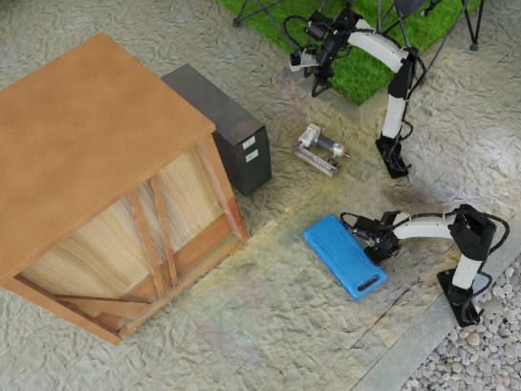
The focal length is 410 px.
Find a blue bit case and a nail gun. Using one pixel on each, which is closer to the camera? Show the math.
Blue bit case: pixel (347, 262), depth ≈ 141.9 cm
Nail gun: pixel (314, 135), depth ≈ 169.4 cm
Compare the depths: 141.9 < 169.4
Closer to the camera: blue bit case
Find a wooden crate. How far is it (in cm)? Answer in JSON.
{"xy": [85, 129], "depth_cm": 97.9}
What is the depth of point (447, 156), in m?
1.66
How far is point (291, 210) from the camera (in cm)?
158.3
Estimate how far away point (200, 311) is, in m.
1.42
